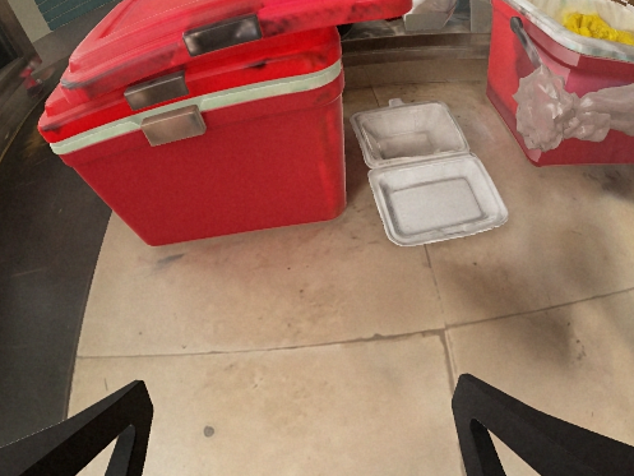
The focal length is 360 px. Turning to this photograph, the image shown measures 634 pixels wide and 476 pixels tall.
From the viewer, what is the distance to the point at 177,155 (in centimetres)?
35.7

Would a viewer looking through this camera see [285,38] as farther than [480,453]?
Yes

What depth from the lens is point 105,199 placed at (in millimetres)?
402

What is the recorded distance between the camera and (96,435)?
0.067 m

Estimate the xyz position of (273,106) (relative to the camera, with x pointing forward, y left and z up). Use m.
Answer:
(0.318, 0.039, 0.121)

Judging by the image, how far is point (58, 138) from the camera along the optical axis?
303mm

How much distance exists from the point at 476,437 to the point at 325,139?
32.2 centimetres

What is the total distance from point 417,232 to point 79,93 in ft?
1.378

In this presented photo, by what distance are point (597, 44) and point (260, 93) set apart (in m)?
0.416

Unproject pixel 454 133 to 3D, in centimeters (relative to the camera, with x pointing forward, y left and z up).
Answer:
(52.6, -21.6, 16.5)

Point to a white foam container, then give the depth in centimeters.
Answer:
(417,149), 55.7 centimeters

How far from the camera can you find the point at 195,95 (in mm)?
296

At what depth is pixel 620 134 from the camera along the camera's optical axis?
1.408ft

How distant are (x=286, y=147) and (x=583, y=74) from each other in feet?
1.294

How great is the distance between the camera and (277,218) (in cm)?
47.1

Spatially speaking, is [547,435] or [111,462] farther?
[111,462]

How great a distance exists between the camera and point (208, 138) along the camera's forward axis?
0.344 m

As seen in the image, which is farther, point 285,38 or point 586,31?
point 586,31
